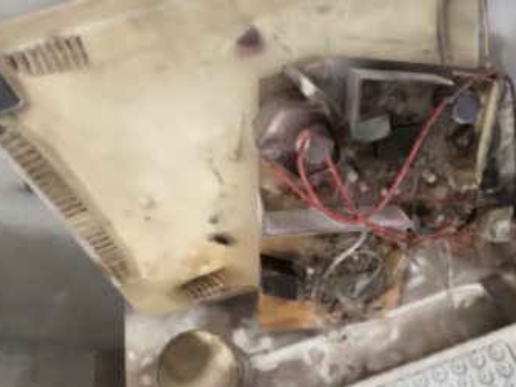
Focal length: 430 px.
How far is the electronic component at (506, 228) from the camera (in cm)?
47.5
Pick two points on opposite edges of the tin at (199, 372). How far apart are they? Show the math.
Physical size ≈ 10.4 cm
Opposite edges: (154, 372), (254, 372)
Size in the image = 254 - 154 = 100 px
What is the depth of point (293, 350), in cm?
47.9
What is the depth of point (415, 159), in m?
0.393
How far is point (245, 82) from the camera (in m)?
0.341
